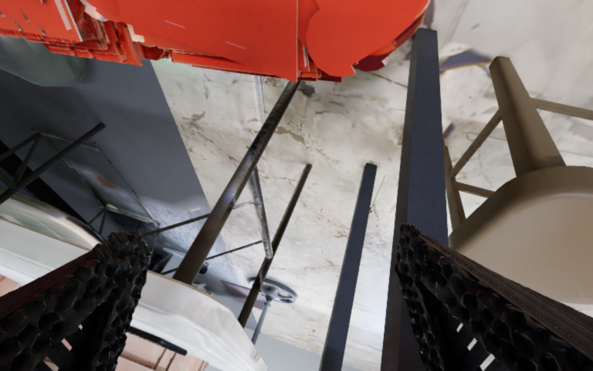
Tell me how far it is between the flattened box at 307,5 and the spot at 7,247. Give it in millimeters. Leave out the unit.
395
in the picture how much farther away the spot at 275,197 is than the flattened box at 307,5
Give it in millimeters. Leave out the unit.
1180
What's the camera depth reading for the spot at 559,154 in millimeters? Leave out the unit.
425
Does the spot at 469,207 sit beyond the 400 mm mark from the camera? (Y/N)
Y.
